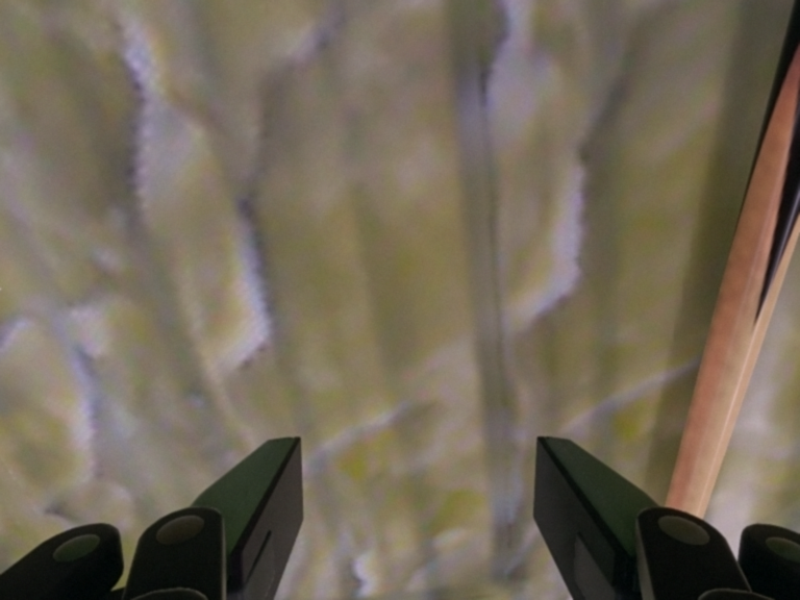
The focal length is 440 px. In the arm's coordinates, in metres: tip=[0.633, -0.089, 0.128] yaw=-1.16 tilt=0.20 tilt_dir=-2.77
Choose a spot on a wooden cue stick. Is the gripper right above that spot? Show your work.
Wooden cue stick: at (759, 216)
Where the gripper would land: (412, 338)
Offset right in the image ≈ 0.106 m
Offset up in the image ≈ 0.048 m
Image right, in the arm's axes = (cos(yaw), sin(yaw)) = (cos(-1.16), sin(-1.16)) = (0.399, -0.917)
Image up, in the arm's axes = (-sin(yaw), cos(yaw)) = (0.917, 0.399)
Move = offset right × image right + offset up × image up = 0.106 × (0.399, -0.917) + 0.048 × (0.917, 0.399) = (0.086, -0.078) m
Target = tip + move = (0.633, -0.089) + (0.086, -0.078) = (0.719, -0.167) m
Length of the move = √(0.086² + (-0.078)²) = 0.116 m
Lined up (within 0.02 m)? 0.116 ≥ 0.02, so no
